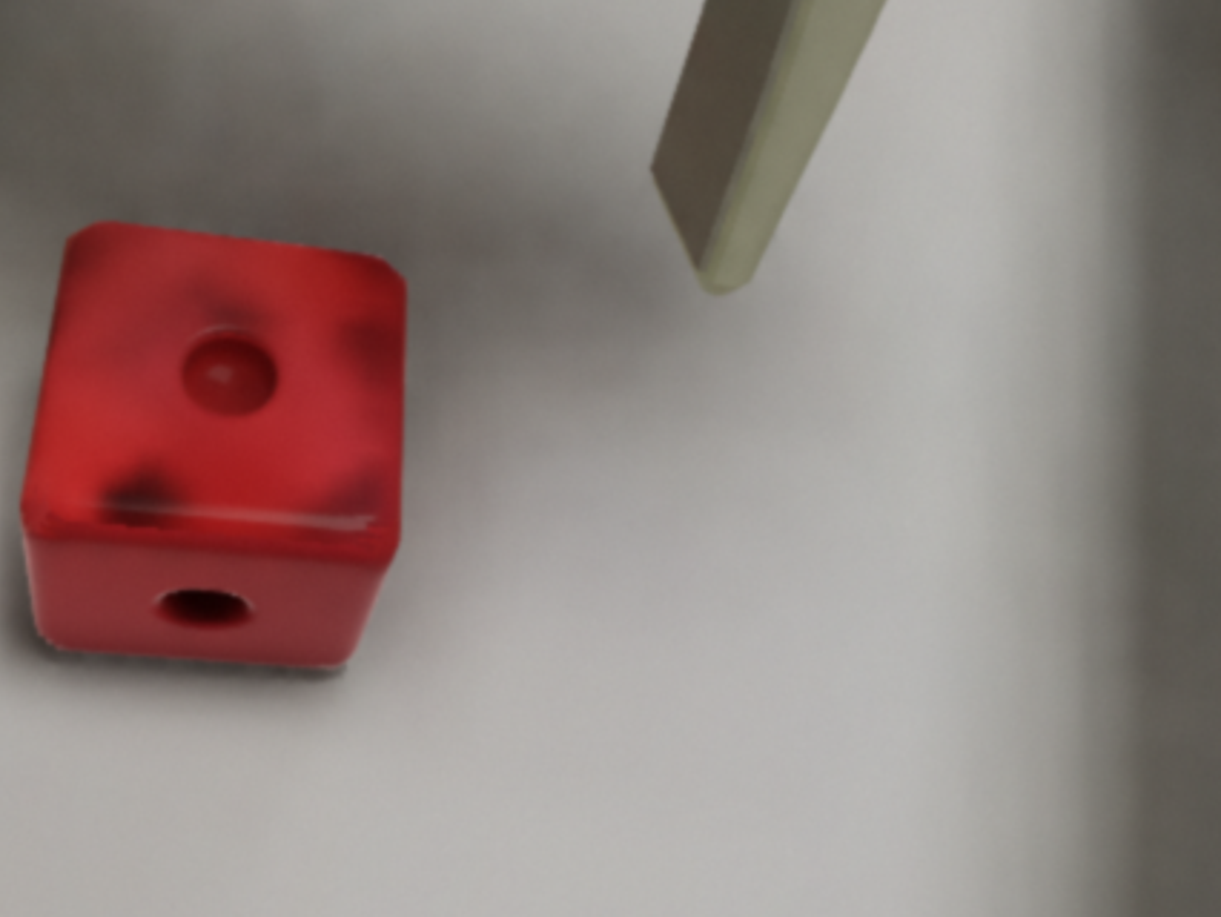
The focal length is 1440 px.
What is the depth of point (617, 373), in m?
0.19
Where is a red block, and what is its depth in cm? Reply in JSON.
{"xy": [164, 517], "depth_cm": 12.9}
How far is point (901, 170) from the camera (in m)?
0.22
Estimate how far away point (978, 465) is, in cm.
19.6
